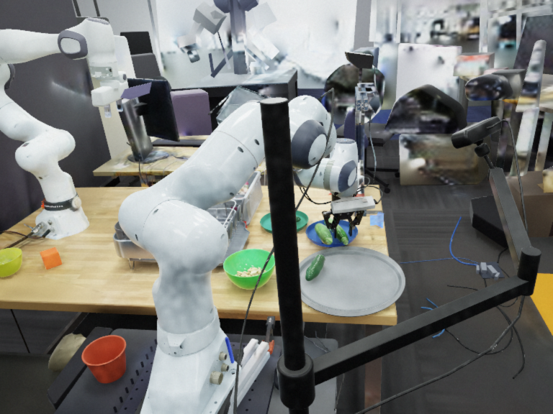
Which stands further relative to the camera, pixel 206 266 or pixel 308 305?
pixel 308 305

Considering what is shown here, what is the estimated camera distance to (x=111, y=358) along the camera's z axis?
1.056 m

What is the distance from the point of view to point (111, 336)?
1.043m

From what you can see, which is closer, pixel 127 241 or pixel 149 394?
pixel 149 394

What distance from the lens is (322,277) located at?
1338mm

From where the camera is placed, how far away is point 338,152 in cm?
130.3

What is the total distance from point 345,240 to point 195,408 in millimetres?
805

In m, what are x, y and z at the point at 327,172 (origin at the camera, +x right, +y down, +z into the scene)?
(0.146, -0.099, 1.276)

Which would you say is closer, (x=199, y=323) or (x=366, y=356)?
(x=366, y=356)

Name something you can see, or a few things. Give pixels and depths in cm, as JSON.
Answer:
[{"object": "dark green pepper", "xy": [310, 274], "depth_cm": 130.9}, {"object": "red pot", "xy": [103, 367], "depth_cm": 96.9}]

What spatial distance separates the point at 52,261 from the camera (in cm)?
151.0

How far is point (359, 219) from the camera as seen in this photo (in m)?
1.484

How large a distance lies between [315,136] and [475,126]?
0.315 meters

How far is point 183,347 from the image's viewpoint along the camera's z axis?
0.820 m

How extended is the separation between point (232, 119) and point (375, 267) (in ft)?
2.467

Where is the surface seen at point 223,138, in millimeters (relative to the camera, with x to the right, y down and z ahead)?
(-96, -125, 806)

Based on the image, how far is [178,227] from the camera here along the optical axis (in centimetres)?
70.4

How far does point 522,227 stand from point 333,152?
71.6 cm
